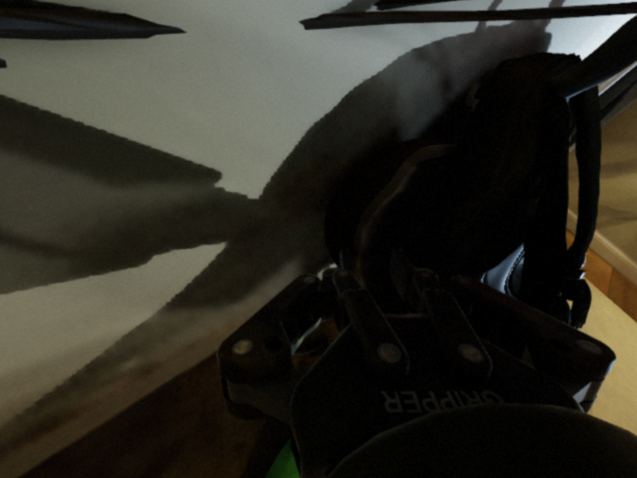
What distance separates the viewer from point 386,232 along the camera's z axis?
33.9cm

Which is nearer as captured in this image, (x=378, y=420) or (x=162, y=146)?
(x=378, y=420)

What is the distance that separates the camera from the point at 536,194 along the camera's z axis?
0.443 ft

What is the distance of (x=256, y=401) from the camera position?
0.247 ft

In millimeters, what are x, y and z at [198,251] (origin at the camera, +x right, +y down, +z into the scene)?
(-70, 7, 140)

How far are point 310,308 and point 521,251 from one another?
315 millimetres

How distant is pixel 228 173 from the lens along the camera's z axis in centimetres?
10.3

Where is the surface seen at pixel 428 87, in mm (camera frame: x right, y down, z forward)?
(73, -99, 132)

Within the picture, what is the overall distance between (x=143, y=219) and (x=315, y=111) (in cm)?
8.8

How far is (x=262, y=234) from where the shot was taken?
16.7 cm

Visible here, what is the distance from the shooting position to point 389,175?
14.1 centimetres

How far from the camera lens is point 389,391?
63mm

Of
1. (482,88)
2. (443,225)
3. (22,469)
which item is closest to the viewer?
(443,225)

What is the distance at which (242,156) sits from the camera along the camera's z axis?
3.89 inches

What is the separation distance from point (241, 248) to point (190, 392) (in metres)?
0.210

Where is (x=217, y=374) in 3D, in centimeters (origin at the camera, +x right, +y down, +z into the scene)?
(-11.5, 15.9, 28.0)

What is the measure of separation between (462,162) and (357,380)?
0.135 meters

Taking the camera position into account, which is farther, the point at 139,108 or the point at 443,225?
the point at 443,225

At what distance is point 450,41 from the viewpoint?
11.0cm

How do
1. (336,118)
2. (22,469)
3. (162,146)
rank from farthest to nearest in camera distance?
(22,469)
(336,118)
(162,146)

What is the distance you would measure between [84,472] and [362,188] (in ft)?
1.147

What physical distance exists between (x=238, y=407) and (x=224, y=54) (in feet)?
0.365
